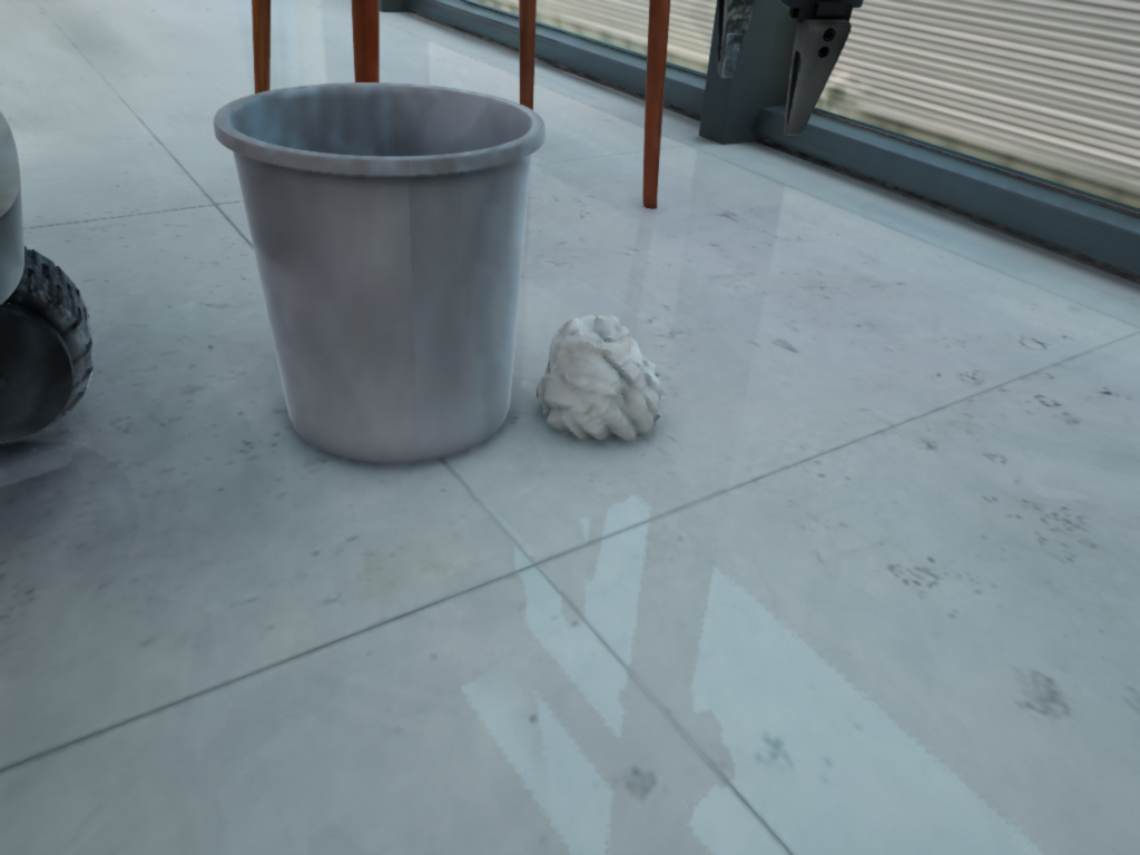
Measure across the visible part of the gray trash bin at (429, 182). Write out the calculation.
Actual span ≈ 31.1 cm
Edges: (379, 82), (379, 462)
Span in the image = 462 − 82 = 380 px
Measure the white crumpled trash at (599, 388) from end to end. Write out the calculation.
Actual span ≈ 10.1 cm
Edges: (598, 439), (601, 316)
Span in the image = √((601 − 598)² + (439 − 316)²) = 123 px
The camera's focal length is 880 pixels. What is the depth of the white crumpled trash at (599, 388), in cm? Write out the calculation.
Depth = focal length × actual span ÷ span in the image = 880 × 10.1 ÷ 123 = 72.3 cm
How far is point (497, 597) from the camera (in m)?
0.57
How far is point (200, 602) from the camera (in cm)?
54.6
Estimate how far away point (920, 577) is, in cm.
60.7
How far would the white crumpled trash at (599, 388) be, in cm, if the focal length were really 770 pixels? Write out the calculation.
Depth = focal length × actual span ÷ span in the image = 770 × 10.1 ÷ 123 = 63.2 cm
